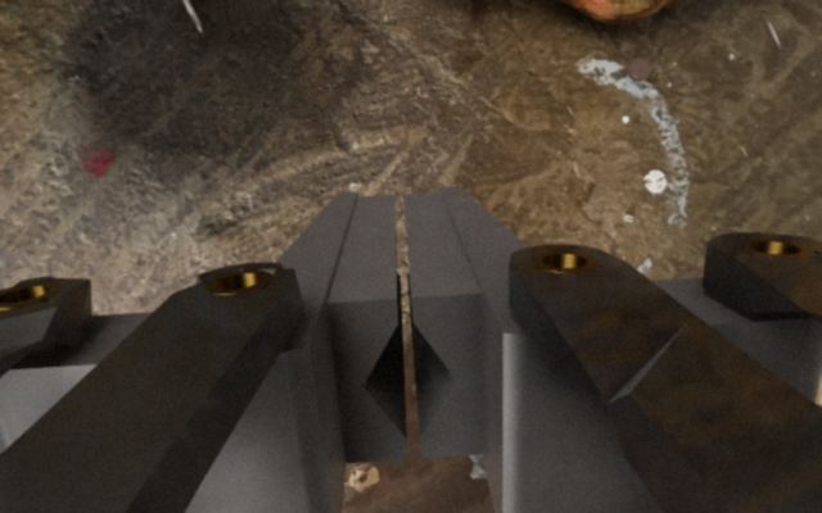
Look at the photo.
Operator: The gripper tips — how far from the surface at [799, 127]? I need it in meters. Leave out the unit.
Robot: 0.145
Operator: How would you describe where the surface at [30, 248] is, relative to the fingers, on all three gripper axes? I need it in meters. Leave out the unit. Count right and down and forward as positive.
Robot: [-0.114, +0.016, +0.053]
Operator: How close are the fingertips to the surface at [66, 105], distance-wise? I need it in meters. Leave out the unit.
Robot: 0.128
